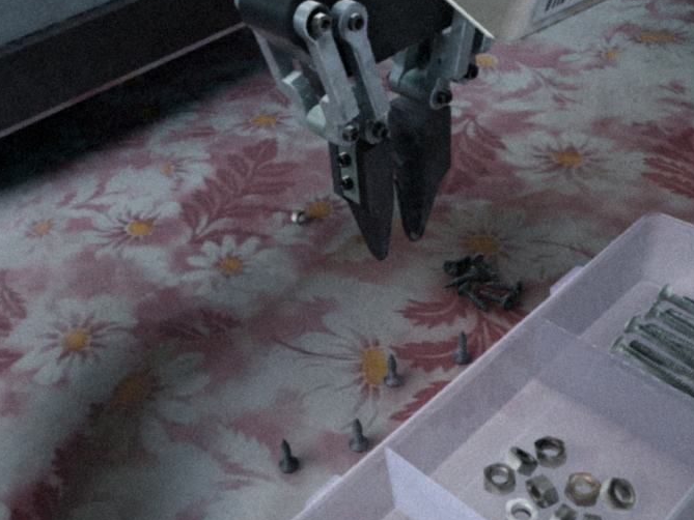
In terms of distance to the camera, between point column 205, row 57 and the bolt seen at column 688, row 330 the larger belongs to point column 205, row 57.
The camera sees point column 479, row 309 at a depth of 34.9cm.
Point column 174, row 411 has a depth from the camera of 31.4cm.
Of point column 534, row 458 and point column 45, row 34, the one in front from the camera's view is point column 534, row 458.
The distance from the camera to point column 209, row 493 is 28.2cm.
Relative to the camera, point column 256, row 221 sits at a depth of 41.5cm.
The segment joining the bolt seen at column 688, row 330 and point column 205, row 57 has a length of 40.9cm.
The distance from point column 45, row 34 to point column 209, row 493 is 29.3cm.
